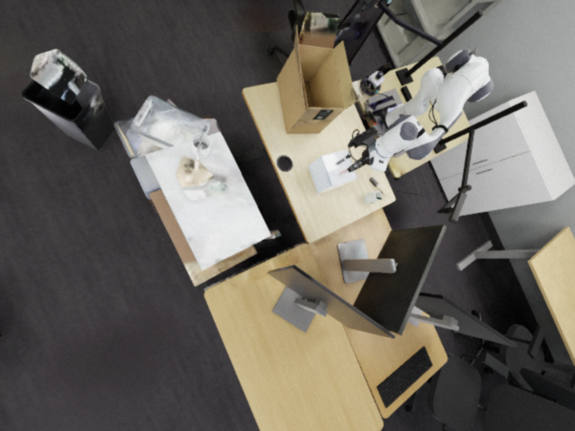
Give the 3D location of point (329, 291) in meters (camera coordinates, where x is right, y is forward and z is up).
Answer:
(0.158, 0.995, -0.287)

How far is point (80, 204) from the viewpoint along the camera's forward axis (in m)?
1.741

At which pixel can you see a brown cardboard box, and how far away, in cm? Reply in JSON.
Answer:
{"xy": [304, 92], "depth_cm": 122.8}

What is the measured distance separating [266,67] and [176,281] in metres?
2.008

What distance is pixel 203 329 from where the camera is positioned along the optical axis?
74.13 inches

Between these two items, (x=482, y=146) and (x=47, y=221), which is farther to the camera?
(x=482, y=146)

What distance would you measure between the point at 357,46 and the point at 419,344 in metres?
2.157

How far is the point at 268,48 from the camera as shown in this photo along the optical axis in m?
2.413

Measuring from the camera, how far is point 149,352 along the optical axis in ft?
5.725

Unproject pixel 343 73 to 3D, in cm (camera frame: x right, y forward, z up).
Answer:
(27.7, 129.9, 70.4)

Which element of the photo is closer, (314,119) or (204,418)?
(314,119)

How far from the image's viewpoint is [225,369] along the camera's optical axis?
6.205 ft

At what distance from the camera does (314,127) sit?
1438 millimetres

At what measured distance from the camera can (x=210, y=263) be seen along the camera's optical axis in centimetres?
104.2

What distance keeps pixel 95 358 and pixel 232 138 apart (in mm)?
1791

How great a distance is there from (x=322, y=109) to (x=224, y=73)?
56.57 inches

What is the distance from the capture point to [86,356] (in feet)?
5.332

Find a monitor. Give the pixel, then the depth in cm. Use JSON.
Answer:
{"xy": [383, 286], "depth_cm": 118.2}

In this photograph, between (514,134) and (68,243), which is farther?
(514,134)
